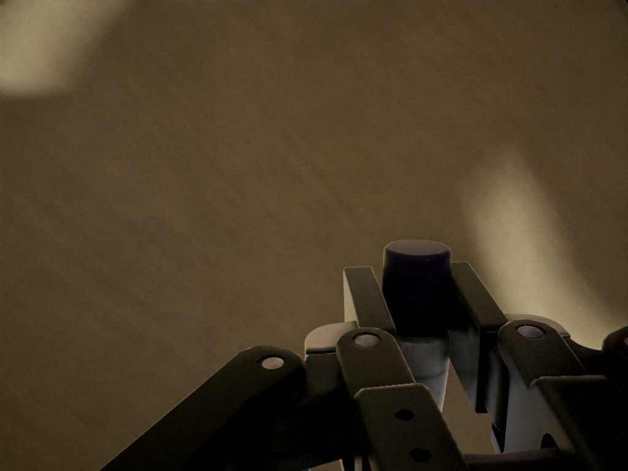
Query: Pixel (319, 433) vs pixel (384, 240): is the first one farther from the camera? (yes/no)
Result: No.
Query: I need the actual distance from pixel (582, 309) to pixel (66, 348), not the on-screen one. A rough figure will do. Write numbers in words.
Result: Twenty centimetres.
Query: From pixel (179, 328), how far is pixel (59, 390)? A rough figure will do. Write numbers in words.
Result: Five centimetres.
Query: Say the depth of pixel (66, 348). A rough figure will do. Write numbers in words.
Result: Twenty-four centimetres.
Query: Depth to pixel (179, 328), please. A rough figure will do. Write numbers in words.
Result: Twenty-four centimetres.
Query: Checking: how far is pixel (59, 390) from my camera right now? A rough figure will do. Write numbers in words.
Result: Twenty-five centimetres.
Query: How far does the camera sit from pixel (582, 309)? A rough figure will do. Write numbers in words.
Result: Twenty-five centimetres.
